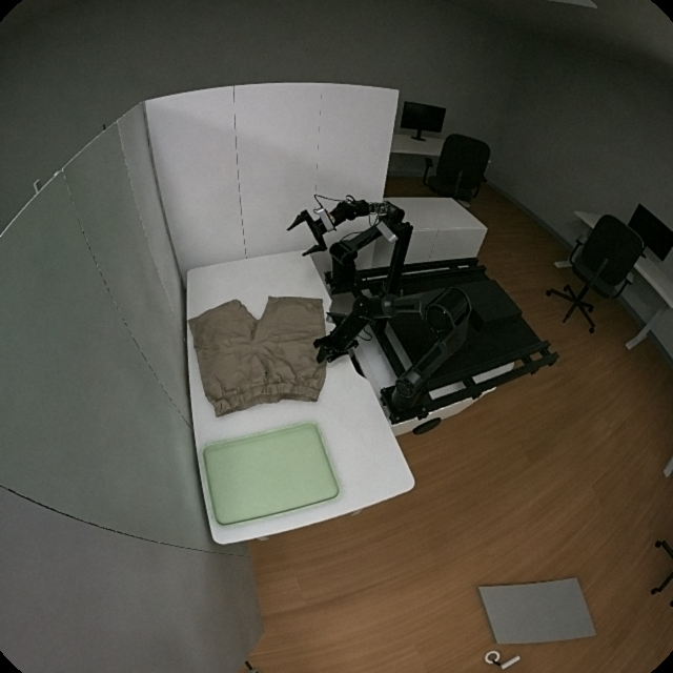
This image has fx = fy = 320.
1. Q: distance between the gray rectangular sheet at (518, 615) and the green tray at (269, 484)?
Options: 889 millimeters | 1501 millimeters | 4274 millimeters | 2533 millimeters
1501 millimeters
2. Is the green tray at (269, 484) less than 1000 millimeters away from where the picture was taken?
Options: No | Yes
Yes
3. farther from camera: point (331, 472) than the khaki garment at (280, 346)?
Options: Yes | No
No
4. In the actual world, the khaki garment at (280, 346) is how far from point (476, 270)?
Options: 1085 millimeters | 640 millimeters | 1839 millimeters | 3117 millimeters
1085 millimeters
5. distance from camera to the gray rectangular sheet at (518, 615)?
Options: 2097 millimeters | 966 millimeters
966 millimeters
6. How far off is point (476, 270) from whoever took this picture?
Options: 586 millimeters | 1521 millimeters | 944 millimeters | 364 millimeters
1521 millimeters
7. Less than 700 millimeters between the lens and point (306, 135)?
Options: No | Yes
No
